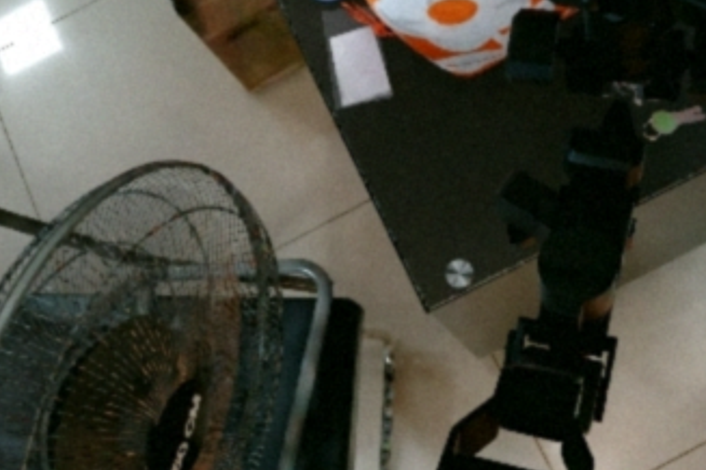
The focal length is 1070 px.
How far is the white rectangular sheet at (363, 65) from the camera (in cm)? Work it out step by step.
True size ≈ 11.6 cm
Edge pixels: (355, 2), (369, 101)
Apparent size = √((369 - 355)² + (101 - 2)²) = 100 px
Depth = focal length · true size / apparent size = 1070 · 11.6 / 100 = 124.1 cm
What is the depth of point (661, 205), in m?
1.28
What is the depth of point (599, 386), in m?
0.81
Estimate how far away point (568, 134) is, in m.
0.82
